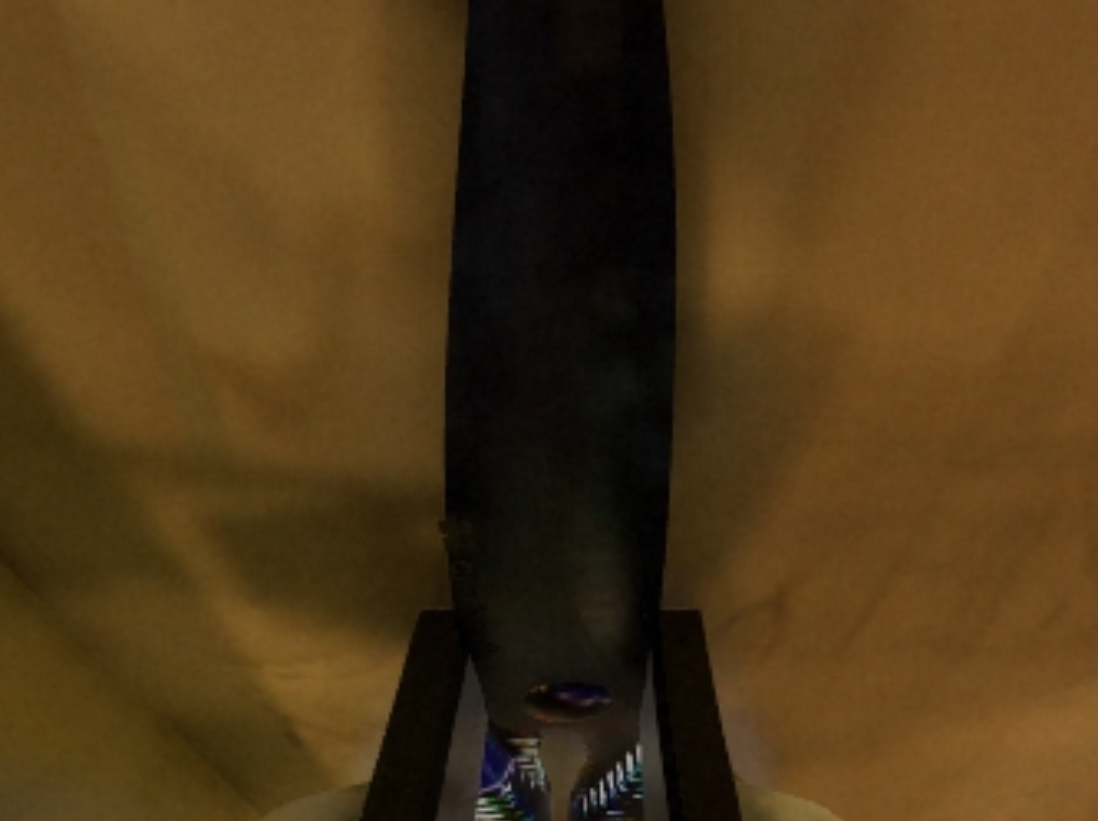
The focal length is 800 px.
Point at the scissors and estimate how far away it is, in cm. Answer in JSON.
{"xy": [542, 8], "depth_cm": 3.8}
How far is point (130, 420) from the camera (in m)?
0.080
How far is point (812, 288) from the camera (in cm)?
6.7
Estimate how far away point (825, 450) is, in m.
0.083
